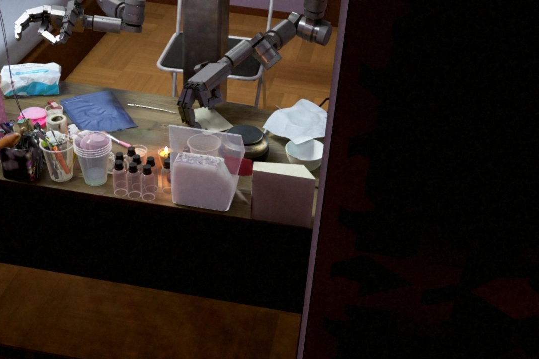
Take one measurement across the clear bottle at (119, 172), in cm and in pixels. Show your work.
True span ≈ 10.4 cm
Endpoints: (118, 159), (121, 196)
Span in pixels = √((121 - 118)² + (196 - 159)²) = 37 px
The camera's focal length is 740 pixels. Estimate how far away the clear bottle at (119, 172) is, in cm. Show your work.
Distance from the camera = focal length × true span / span in pixels = 740 × 10.4 / 37 = 208.0 cm
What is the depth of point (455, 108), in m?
1.09
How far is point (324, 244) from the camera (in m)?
1.28
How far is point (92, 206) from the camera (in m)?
2.08
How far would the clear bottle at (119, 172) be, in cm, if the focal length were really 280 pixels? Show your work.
Distance from the camera = focal length × true span / span in pixels = 280 × 10.4 / 37 = 78.7 cm
